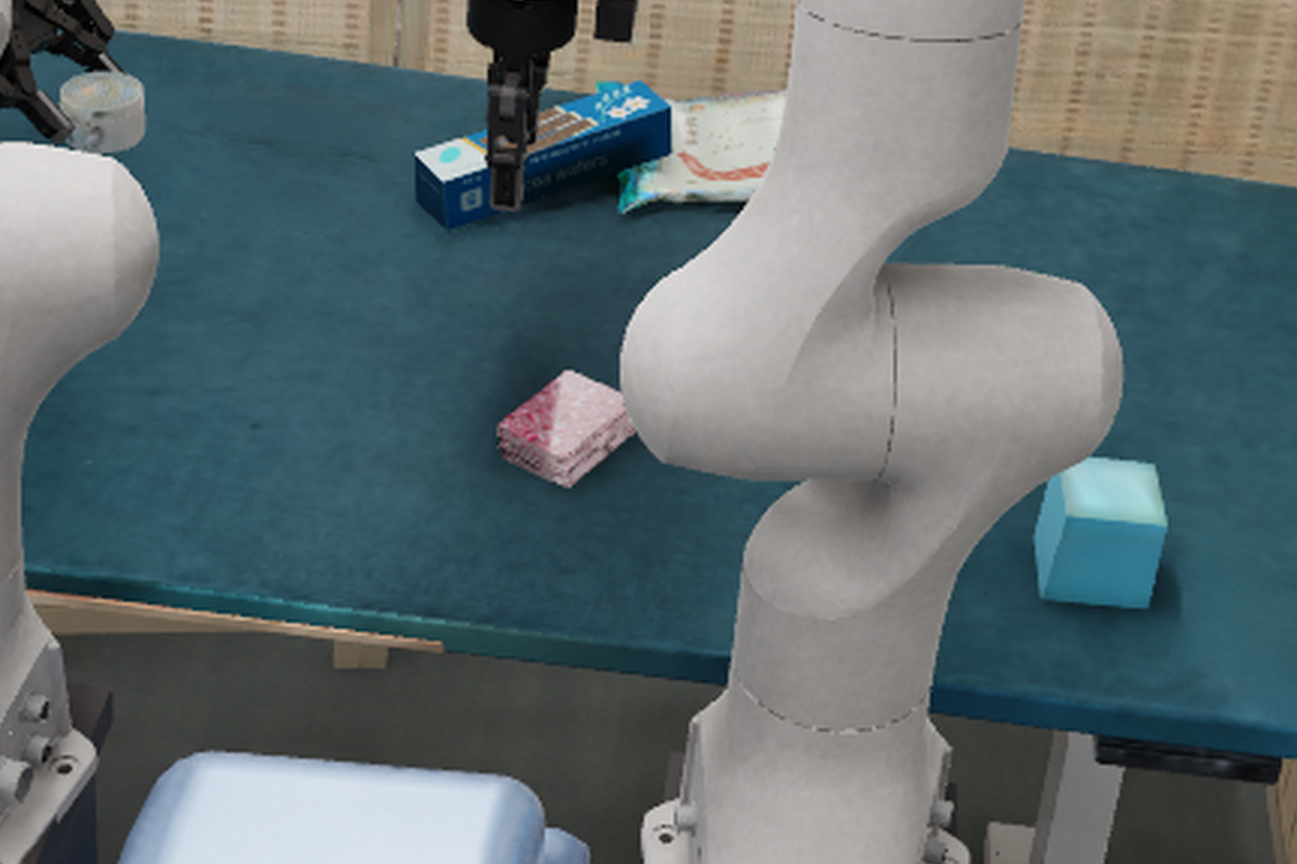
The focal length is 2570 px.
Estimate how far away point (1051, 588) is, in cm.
171.0
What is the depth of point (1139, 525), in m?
1.689
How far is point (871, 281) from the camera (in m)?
1.244
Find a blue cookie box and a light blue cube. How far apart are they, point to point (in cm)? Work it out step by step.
Blue cookie box: at (639, 112), depth ≈ 209.1 cm
Light blue cube: at (1075, 540), depth ≈ 169.1 cm
Offset across the image ≈ 42.8 cm
Depth offset = 209.1 - 169.1 = 40.0 cm
Straight-line distance = √(offset across the image² + depth offset²) = √(42.8² + 40.0²) = 58.6 cm
